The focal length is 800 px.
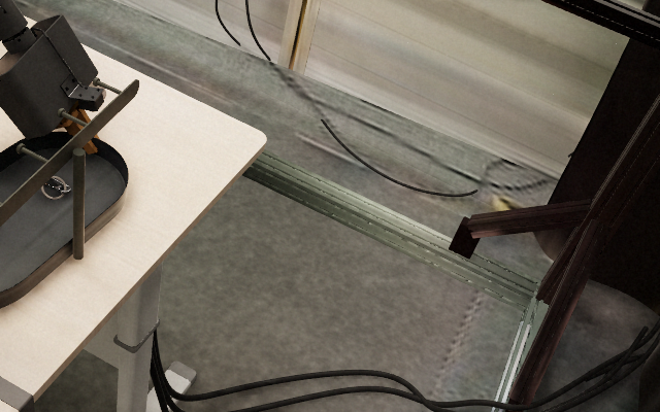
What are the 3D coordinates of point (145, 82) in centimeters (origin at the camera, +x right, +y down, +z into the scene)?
(-27.3, -18.3, 118.6)

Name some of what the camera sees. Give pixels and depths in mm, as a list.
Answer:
- silver carabiner clip (62,182): 996 mm

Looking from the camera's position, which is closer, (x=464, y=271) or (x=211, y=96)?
(x=464, y=271)

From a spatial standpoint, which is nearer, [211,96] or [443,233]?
[443,233]

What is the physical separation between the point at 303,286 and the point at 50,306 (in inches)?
37.36

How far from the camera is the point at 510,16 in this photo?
182.7cm

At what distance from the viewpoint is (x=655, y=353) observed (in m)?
1.766

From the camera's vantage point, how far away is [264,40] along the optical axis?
2192 mm

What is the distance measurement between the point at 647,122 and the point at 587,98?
39.9cm

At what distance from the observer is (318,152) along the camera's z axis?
2124mm

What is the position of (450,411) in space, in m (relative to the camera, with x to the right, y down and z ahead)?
(0.238, 0.407, 1.585)

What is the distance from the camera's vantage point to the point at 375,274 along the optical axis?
73.53 inches

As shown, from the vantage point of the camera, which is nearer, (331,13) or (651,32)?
(651,32)

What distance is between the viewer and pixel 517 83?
1.918 meters

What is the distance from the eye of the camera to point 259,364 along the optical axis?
5.353 ft

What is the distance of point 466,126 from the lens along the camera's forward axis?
6.739 ft

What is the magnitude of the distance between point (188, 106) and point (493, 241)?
1.087m

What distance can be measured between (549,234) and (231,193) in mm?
790
